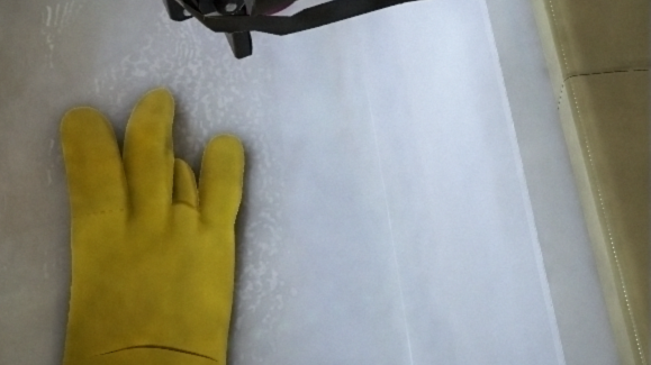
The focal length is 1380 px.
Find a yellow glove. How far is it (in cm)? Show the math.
Location: (141, 208)
Edges: (70, 253), (234, 258)
Size in pixels = sqrt((234 - 70)^2 + (258 - 253)^2) = 164 px
Physical size: about 9.3 cm
Depth = focal length * physical size / size in pixels = 1380 * 9.3 / 164 = 78.3 cm
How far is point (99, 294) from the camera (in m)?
0.762
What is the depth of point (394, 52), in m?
0.836
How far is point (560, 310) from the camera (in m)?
0.607
